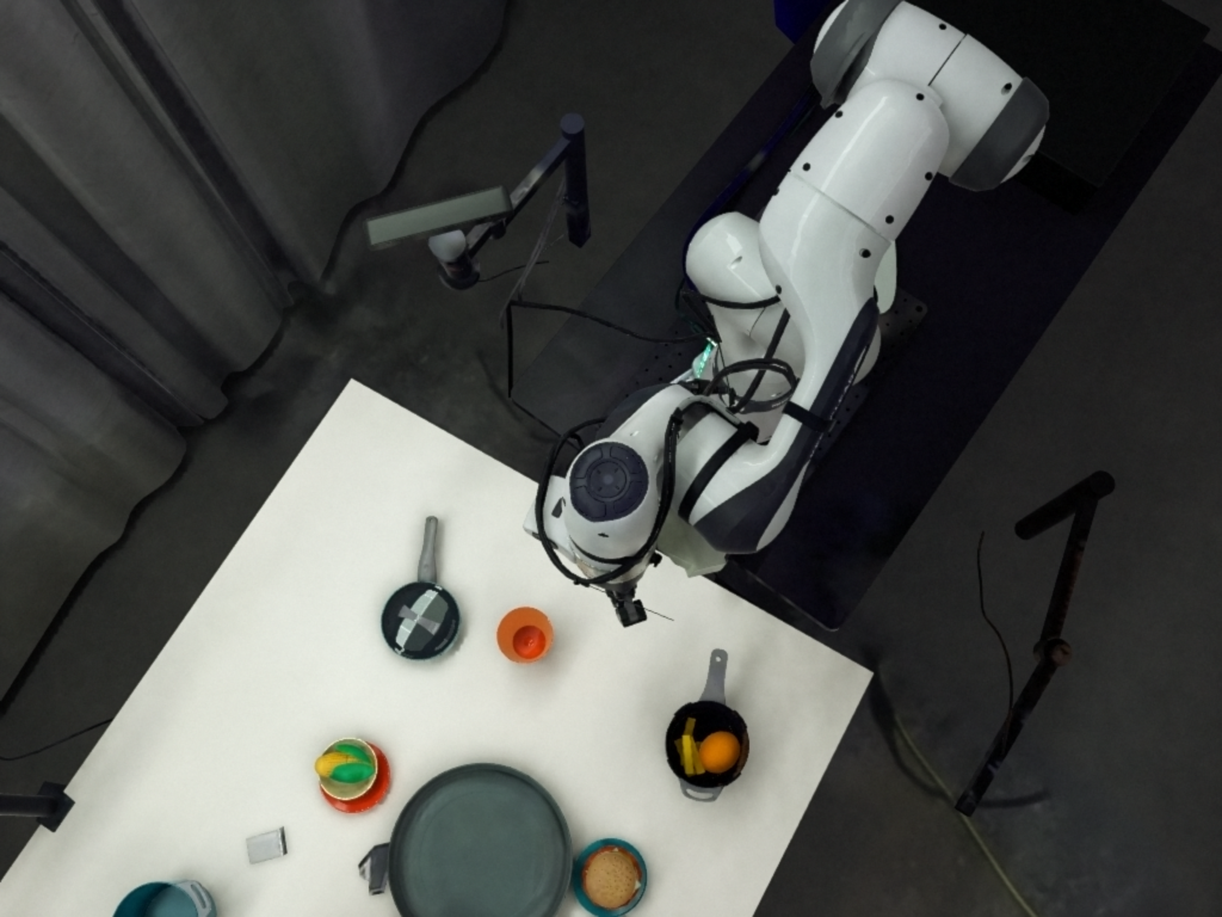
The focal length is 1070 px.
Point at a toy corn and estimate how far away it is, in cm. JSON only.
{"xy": [356, 758], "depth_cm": 147.1}
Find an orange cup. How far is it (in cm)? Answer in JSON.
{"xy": [532, 631], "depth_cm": 155.9}
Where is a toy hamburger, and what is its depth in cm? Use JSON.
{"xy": [611, 885], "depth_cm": 139.8}
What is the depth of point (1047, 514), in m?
1.47
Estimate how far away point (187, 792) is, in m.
1.50
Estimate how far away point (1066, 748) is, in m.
2.25
